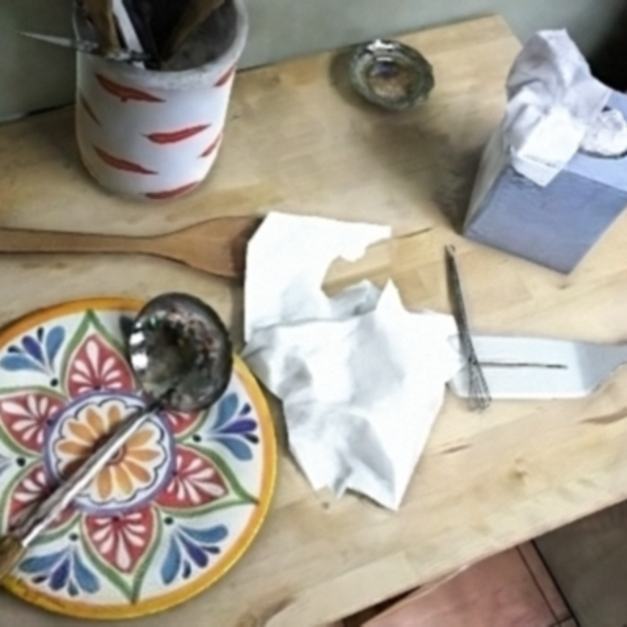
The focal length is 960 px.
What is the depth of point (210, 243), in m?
0.886
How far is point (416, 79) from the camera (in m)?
1.004
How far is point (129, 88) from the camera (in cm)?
76.7
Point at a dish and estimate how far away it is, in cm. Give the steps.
Position in the image: (402, 68)
Edges: (351, 54), (430, 93)
Span in the image = sqrt((430 - 351)^2 + (93 - 54)^2) = 88 px
Real span ≈ 9.0 cm
Depth = focal length * real span / span in the image = 960 * 9.0 / 88 = 98.2 cm
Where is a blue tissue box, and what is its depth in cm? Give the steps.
Position in the image: (558, 162)
Edges: (531, 261), (591, 75)
Span in the image = sqrt((591 - 531)^2 + (261 - 75)^2) = 195 px
Real span ≈ 18.2 cm
Depth = focal length * real span / span in the image = 960 * 18.2 / 195 = 89.6 cm
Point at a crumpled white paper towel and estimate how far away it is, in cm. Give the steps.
Position in the image: (366, 420)
Edges: (244, 349), (453, 376)
Span in the image = sqrt((453 - 244)^2 + (376 - 349)^2) = 211 px
Real span ≈ 18.8 cm
Depth = focal length * real span / span in the image = 960 * 18.8 / 211 = 85.5 cm
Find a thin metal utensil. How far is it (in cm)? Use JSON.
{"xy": [461, 300], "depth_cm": 89.0}
